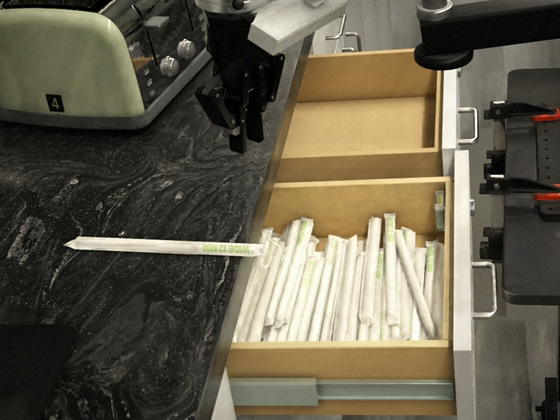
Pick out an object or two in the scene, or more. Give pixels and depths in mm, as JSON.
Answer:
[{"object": "white wrapped straw", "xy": [209, 246], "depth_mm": 1227}]

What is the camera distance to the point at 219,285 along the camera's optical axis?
117.8 centimetres

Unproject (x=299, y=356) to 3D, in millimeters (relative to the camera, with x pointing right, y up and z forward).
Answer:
(21, -161, 1189)

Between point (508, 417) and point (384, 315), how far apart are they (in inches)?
38.17

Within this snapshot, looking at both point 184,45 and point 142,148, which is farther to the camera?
point 184,45

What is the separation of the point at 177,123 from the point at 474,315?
19.98 inches

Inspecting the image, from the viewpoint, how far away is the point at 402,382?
1.181 meters

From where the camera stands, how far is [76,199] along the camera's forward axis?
1.375m

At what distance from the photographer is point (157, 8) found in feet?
4.983

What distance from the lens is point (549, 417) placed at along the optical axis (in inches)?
79.81

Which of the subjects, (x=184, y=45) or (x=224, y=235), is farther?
(x=184, y=45)

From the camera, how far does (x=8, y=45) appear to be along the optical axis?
149.7cm

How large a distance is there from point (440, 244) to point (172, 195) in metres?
0.350

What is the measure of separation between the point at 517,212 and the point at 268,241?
33.3 centimetres

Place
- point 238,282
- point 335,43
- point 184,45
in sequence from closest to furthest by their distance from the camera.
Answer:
point 238,282 → point 184,45 → point 335,43

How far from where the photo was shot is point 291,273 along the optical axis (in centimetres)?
137.5

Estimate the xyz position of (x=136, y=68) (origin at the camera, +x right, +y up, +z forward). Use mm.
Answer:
(-195, 192, 1471)

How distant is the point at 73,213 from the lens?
1346 millimetres
